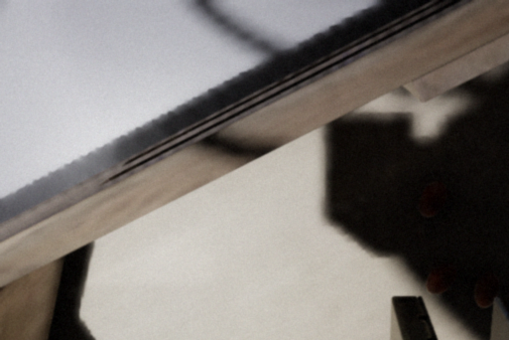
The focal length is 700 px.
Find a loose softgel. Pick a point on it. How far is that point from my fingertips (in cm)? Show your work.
Where the fingertips would meet: pixel (454, 335), depth ≈ 17.0 cm
Loose softgel: pixel (427, 206), depth ≈ 19.5 cm
Forward = object depth − fingertip depth = 19.5 − 17.0 = 2.5 cm
Right of the fingertips ≈ -0.3 cm
Down from the fingertips ≈ -3.3 cm
Straight-line distance = √(forward² + right² + down²) = √(2.5² + (-0.3)² + (-3.3)²) = 4.2 cm
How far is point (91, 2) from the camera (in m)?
0.185
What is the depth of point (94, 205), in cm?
14.9
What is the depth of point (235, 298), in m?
0.209
